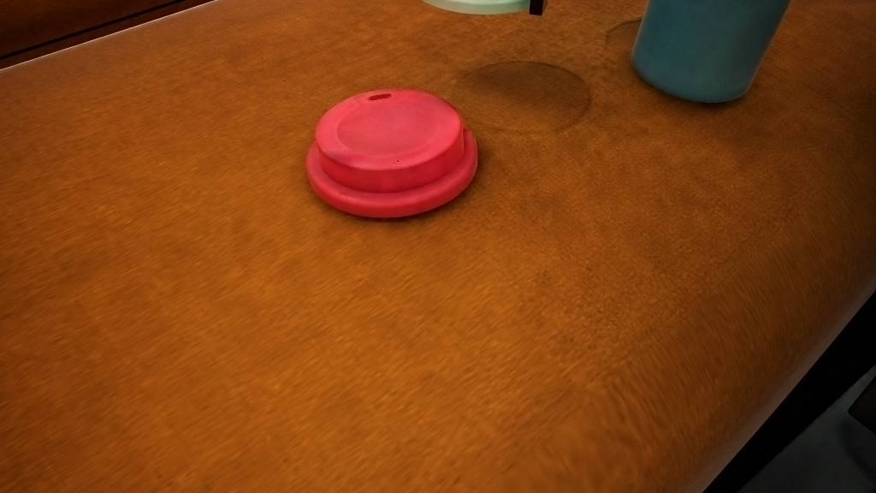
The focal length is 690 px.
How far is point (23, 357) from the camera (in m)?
0.303
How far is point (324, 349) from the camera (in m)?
0.308
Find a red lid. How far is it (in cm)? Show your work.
Position in the image: (386, 127)
Opposite edges: (307, 153), (477, 153)
Span in the image = 477 - 307 = 170 px
Actual span ≈ 9.5 cm
Depth = focal length · actual span / span in the image = 690 · 9.5 / 170 = 38.6 cm
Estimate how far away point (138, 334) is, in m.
0.313
